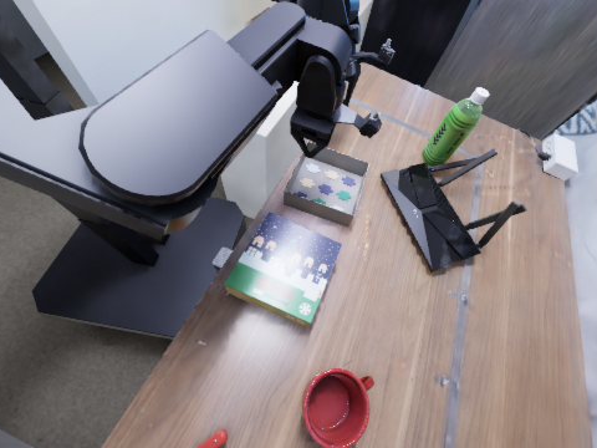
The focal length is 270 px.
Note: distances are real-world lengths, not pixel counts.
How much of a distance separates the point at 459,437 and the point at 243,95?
0.588m

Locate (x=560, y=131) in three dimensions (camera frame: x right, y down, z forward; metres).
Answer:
(0.979, -0.347, 0.887)

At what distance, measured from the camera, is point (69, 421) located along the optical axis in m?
1.106

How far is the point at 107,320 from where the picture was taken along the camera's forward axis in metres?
1.043

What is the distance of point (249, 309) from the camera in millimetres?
490

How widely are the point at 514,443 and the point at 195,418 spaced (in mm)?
519

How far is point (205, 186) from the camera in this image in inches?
9.52

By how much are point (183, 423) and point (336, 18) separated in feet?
2.308

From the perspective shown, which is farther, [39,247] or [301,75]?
[39,247]

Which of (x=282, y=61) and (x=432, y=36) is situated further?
(x=432, y=36)

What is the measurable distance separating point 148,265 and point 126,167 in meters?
1.069

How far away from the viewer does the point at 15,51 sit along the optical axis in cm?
52.5

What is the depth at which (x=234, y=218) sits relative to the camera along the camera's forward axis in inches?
50.13

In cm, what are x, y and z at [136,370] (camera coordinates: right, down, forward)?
(-65.1, 59.8, 119.1)

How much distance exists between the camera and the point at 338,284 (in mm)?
522

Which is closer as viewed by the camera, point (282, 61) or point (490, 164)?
point (282, 61)

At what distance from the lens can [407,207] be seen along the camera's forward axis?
59.1 centimetres
